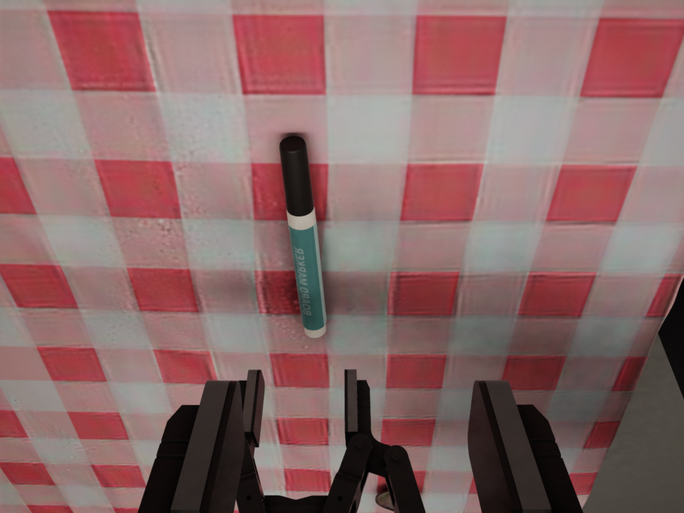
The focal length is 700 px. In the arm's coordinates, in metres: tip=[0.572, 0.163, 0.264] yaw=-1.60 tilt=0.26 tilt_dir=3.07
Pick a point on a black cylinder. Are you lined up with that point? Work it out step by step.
Black cylinder: at (294, 146)
Spot straight below the gripper: above the image
Offset right in the image ≈ -0.029 m
Offset up in the image ≈ -0.071 m
Image right, in the arm's axes = (cos(yaw), sin(yaw)) = (cos(-1.60), sin(-1.60)) = (-0.029, -1.000)
Image up, in the arm's axes = (-sin(yaw), cos(yaw)) = (1.000, -0.029)
Move = offset right · image right + offset up · image up = -0.029 · (-0.029, -1.000) + (-0.071) · (1.000, -0.029) = (-0.070, 0.031) m
New position = tip + move = (0.572, 0.163) + (-0.070, 0.031) = (0.502, 0.194) m
Length of the move = √((-0.070)² + 0.031²) = 0.077 m
Lined up (within 0.02 m)? 0.077 ≥ 0.02, so no
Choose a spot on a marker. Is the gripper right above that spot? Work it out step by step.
Marker: at (306, 235)
Spot straight below the gripper: above the image
Offset right in the image ≈ -0.025 m
Offset up in the image ≈ -0.128 m
Image right, in the arm's axes = (cos(yaw), sin(yaw)) = (cos(-1.60), sin(-1.60)) = (-0.029, -1.000)
Image up, in the arm's axes = (-sin(yaw), cos(yaw)) = (1.000, -0.029)
Move = offset right · image right + offset up · image up = -0.025 · (-0.029, -1.000) + (-0.128) · (1.000, -0.029) = (-0.127, 0.029) m
New position = tip + move = (0.572, 0.163) + (-0.127, 0.029) = (0.445, 0.192) m
Length of the move = √((-0.127)² + 0.029²) = 0.130 m
Lined up (within 0.02 m)? 0.130 ≥ 0.02, so no
